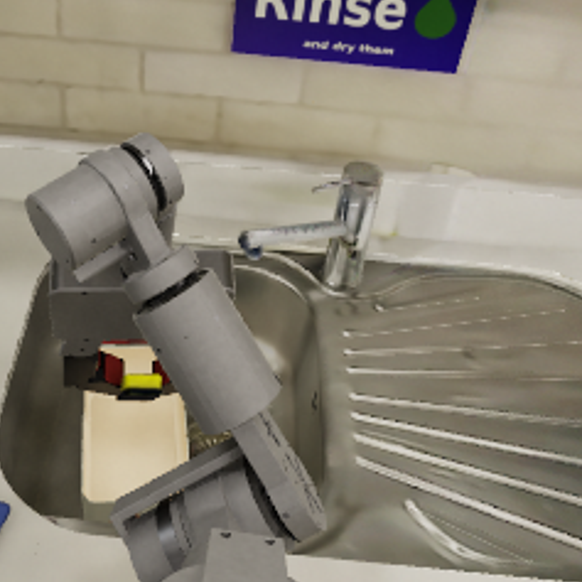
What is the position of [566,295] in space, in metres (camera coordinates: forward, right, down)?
(1.245, 0.371, 0.001)

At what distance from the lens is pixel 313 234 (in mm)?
1064

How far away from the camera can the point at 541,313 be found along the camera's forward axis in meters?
1.21

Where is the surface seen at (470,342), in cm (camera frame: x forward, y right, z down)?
(115.8, 22.5, 6.1)

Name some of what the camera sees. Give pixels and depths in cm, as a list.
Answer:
- chrome tap spout (291,234): 103.3 cm

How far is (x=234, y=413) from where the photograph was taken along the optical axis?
656mm

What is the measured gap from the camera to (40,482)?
1.09 m

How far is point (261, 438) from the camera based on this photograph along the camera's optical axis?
0.67 metres

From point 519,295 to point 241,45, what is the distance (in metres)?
0.51

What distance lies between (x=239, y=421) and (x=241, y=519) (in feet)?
0.25

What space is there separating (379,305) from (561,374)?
0.23 meters

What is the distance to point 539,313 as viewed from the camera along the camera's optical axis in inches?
47.76

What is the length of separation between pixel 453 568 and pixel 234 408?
39.5 centimetres

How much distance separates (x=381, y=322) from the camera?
45.69 inches

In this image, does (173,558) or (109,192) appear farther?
(173,558)

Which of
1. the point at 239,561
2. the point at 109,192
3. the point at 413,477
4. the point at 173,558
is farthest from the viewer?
the point at 413,477

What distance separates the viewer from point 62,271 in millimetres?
795
